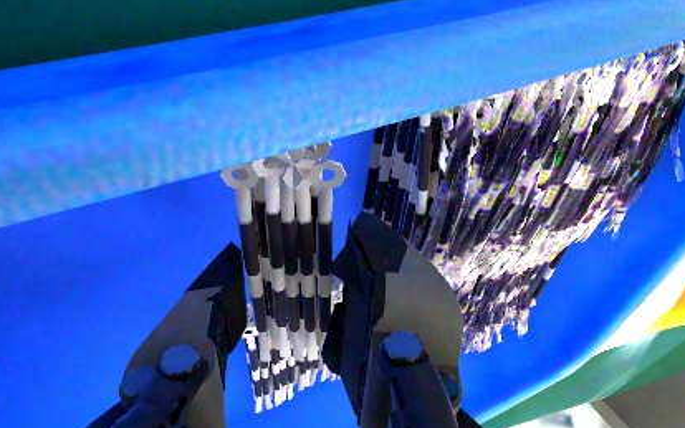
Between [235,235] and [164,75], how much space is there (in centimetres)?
9.2

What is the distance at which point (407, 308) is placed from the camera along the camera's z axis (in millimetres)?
95

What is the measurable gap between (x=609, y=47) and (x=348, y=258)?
0.067 metres

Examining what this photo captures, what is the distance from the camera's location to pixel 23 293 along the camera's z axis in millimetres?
140

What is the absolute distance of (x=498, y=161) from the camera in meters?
0.151

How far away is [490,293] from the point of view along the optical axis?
266 mm

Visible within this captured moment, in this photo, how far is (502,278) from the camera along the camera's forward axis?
0.824ft

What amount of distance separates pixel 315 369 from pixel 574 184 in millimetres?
178

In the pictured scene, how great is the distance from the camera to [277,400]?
10.52 inches

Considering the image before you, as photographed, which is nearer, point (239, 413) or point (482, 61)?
point (482, 61)

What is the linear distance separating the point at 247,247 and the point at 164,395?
0.147 ft

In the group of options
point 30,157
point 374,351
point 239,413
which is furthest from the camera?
point 239,413

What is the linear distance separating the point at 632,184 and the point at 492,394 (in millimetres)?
173

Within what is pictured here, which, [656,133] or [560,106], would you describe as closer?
[560,106]

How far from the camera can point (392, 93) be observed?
0.211 feet

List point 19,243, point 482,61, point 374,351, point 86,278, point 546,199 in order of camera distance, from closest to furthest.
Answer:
point 482,61 → point 374,351 → point 19,243 → point 86,278 → point 546,199

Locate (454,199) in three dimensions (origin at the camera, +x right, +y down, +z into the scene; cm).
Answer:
(3.8, -0.5, 15.2)

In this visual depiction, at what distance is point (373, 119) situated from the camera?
0.066 metres

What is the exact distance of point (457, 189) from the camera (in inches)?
5.93

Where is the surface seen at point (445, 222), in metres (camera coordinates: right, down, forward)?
(0.037, 0.003, 0.159)

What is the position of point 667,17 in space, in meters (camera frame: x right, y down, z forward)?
(0.060, -0.036, 0.086)

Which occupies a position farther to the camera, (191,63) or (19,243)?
(19,243)

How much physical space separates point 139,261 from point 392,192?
10.1cm
